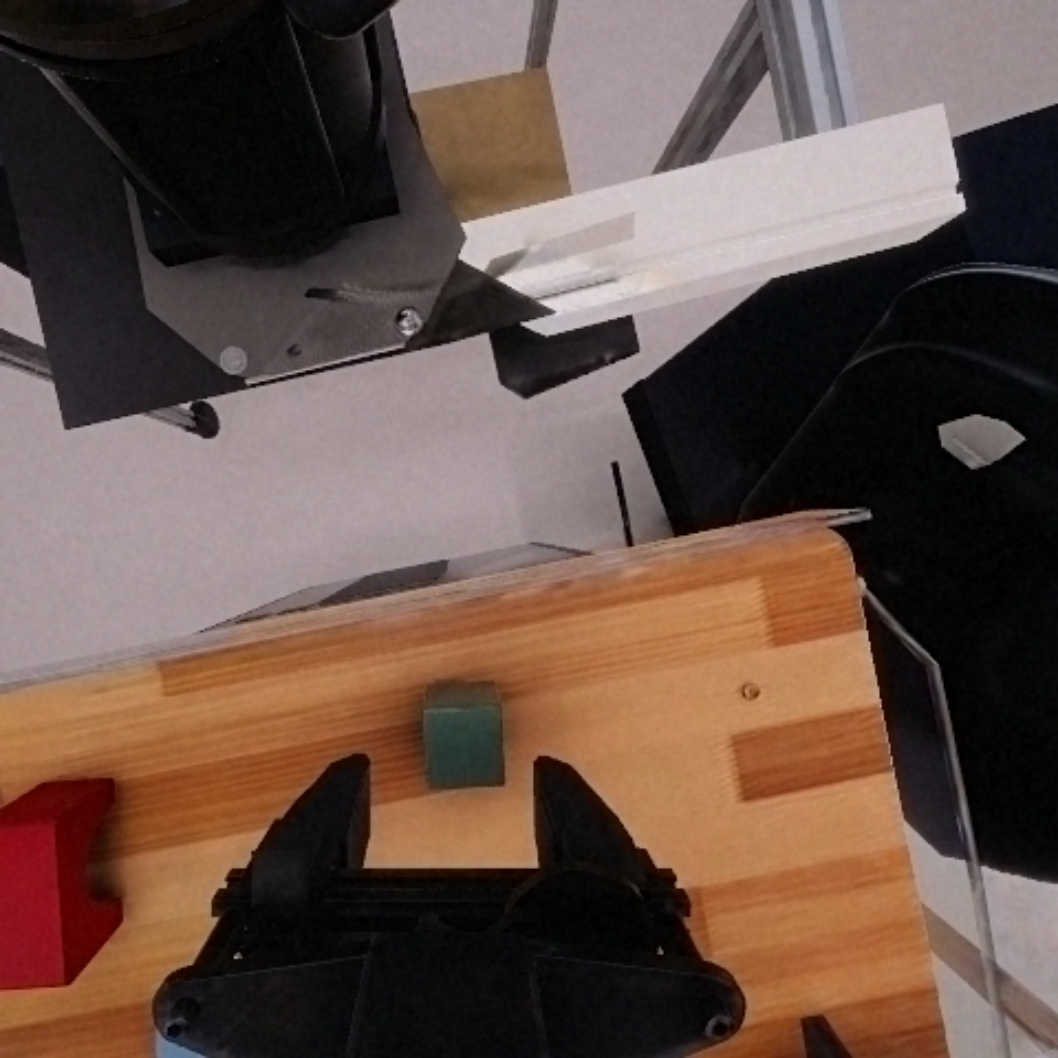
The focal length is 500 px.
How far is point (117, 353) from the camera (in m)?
0.18
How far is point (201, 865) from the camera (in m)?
0.21
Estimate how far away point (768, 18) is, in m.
0.23
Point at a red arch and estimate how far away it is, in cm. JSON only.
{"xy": [34, 871], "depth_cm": 17.5}
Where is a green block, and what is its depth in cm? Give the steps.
Position in the image: (457, 732)
Endpoints: (423, 737), (502, 733)
Size in the image = sqrt((502 - 423)^2 + (737 - 733)^2) = 79 px
True size: about 2.8 cm
Distance from the camera = focal length * true size / size in the image = 500 * 2.8 / 79 = 17.7 cm
